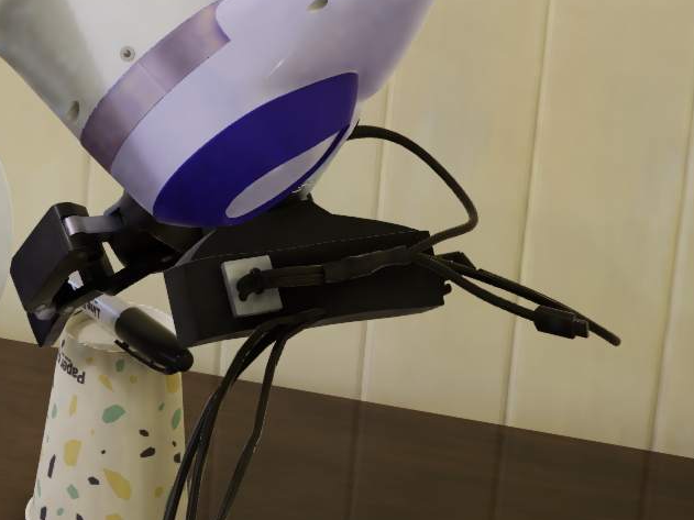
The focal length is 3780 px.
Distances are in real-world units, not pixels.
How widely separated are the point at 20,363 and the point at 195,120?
21.24 inches

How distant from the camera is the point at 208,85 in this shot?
1.606 meters

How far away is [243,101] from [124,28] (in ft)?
0.197

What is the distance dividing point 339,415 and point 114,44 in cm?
51.9

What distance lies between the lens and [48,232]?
1.808 meters

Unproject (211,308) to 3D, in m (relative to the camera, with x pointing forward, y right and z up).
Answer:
(1.725, -0.062, -0.022)

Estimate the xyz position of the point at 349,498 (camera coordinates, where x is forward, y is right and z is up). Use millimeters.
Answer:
(2003, 1, -126)

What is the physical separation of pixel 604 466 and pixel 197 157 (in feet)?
1.711

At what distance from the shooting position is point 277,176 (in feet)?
5.397

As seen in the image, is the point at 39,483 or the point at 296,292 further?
the point at 39,483

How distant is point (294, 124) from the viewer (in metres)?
1.623

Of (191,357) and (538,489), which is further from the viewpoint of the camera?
(538,489)

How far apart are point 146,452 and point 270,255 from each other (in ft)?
0.662

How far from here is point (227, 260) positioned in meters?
1.735

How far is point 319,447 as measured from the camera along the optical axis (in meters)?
2.053

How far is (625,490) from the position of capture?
2036 mm

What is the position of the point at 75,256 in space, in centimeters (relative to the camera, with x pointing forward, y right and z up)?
(180.2, -13.0, 0.2)

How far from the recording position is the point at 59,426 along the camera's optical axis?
1.914 metres

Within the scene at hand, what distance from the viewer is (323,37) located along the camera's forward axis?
1.629m

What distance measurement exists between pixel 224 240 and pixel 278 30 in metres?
0.155
